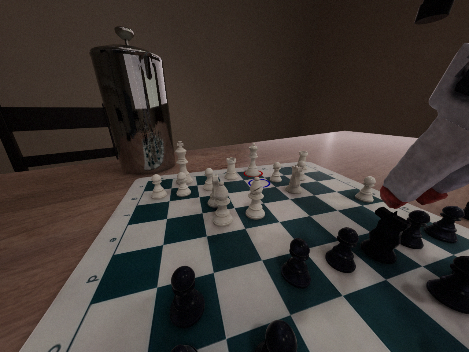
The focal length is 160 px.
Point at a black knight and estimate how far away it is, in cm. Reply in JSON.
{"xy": [384, 253], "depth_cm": 12.7}
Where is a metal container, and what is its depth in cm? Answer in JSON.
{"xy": [125, 94], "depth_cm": 25.5}
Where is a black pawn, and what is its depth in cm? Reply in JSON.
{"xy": [292, 275], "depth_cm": 11.1}
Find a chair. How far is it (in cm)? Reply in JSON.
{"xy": [69, 116], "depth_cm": 81.2}
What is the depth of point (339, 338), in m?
0.085
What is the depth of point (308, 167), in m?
0.336
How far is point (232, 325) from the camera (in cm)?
9.0
